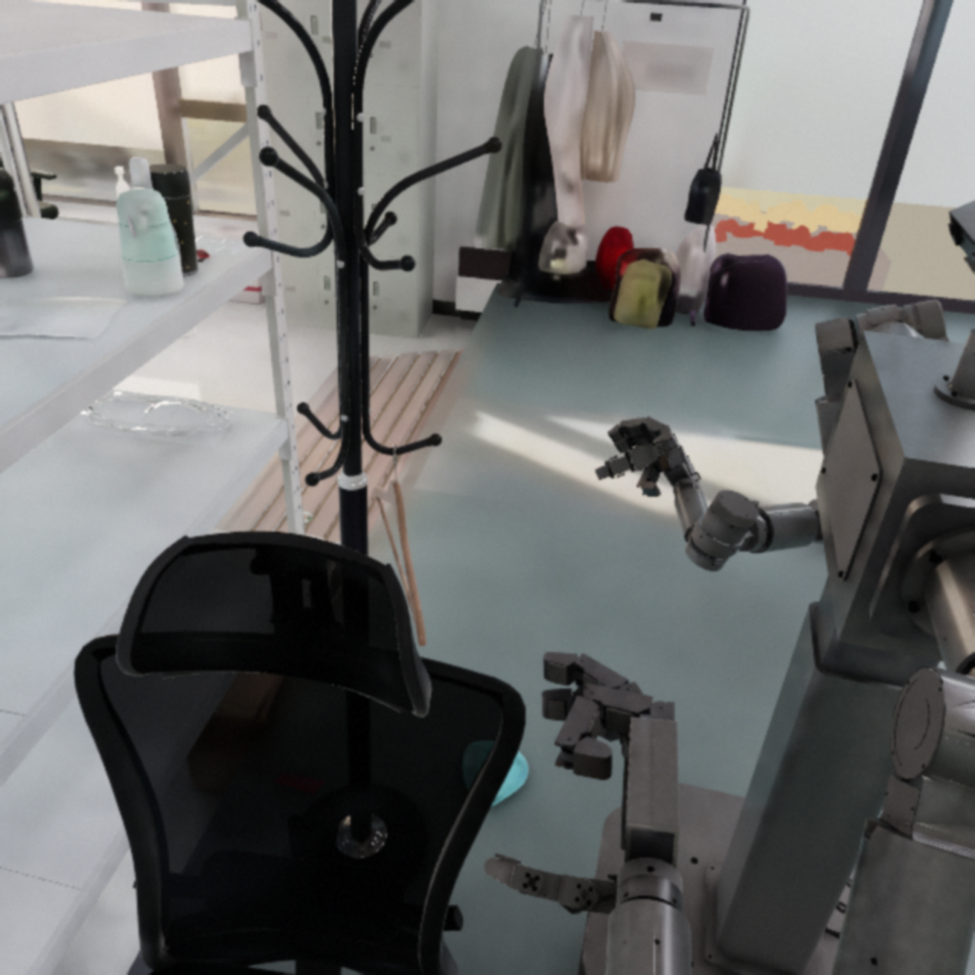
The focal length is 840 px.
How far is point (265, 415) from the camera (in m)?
2.065
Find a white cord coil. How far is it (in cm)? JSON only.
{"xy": [122, 415], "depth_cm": 198.0}
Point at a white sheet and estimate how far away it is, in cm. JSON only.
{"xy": [75, 310], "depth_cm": 145.2}
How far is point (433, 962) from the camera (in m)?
1.079
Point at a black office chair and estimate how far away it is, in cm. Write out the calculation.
Position in the image: (287, 687)
Edges: (99, 753), (517, 753)
Apparent span = 517 − 99 = 418 px
True span ≈ 51.6 cm
Depth = focal length × true span ÷ apparent span = 840 × 51.6 ÷ 418 = 103.7 cm
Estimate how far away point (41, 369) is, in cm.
126.2
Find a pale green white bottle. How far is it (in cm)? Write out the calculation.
Position in the image: (150, 215)
Edges: (136, 157), (156, 296)
Apparent span = √((156 − 136)² + (296 − 157)²) = 140 px
True span ≈ 24.0 cm
Depth = focal length × true span ÷ apparent span = 840 × 24.0 ÷ 140 = 144.0 cm
